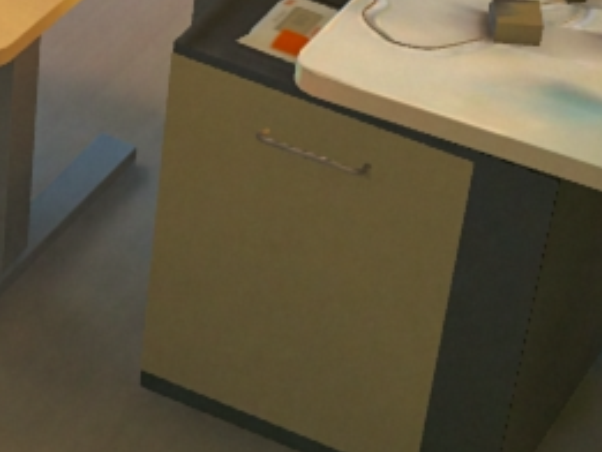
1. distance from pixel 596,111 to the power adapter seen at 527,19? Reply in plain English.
About 0.18 metres, straight-line.
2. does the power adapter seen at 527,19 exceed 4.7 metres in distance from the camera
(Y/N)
N
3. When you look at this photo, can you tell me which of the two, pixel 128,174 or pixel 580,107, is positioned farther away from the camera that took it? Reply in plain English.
The more distant is pixel 128,174.
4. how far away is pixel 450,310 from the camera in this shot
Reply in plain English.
Close to 3.69 metres.
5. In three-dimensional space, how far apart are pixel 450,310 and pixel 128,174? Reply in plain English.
Close to 0.96 metres.
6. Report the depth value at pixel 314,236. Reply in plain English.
The camera is 3.73 metres from pixel 314,236.
